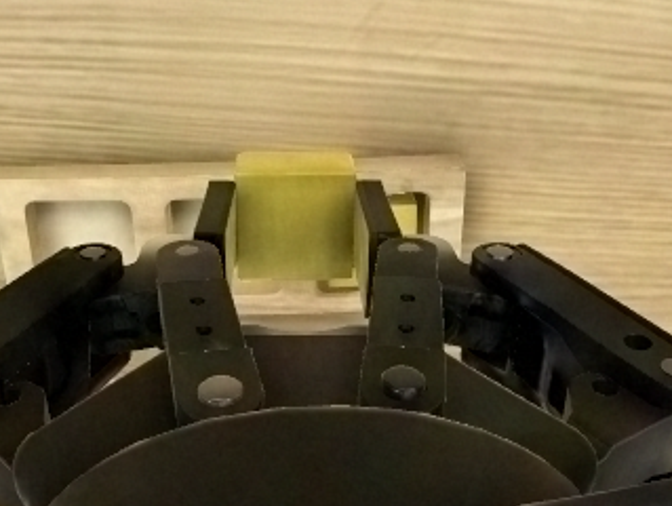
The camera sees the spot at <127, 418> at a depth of 11.1 centimeters.
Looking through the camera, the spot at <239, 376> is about 11.2 centimeters away.
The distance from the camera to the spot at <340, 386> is 12.1 centimeters.
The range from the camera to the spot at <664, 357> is 12.5 centimeters.
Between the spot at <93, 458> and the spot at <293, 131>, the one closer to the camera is the spot at <93, 458>.
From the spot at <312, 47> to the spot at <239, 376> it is 16.5 centimeters.
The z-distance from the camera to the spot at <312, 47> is 25.3 centimeters.
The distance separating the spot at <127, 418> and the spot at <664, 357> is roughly 8.6 centimeters.
